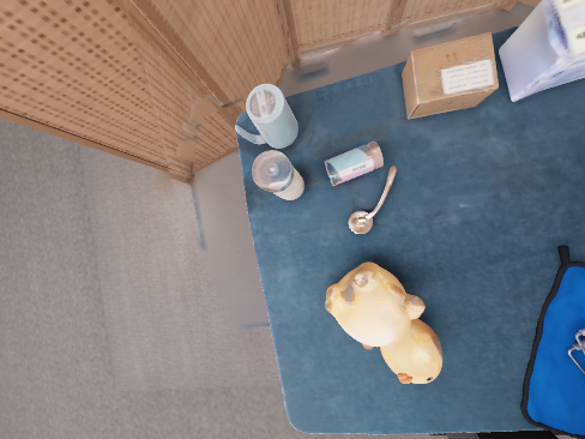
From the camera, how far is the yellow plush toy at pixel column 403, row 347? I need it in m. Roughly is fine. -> Around 0.33 m.
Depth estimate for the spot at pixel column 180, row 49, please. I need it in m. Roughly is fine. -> I'd say 0.62 m.
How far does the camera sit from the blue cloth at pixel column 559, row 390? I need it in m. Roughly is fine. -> 0.36 m, roughly.
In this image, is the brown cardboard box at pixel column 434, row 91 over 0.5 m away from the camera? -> No
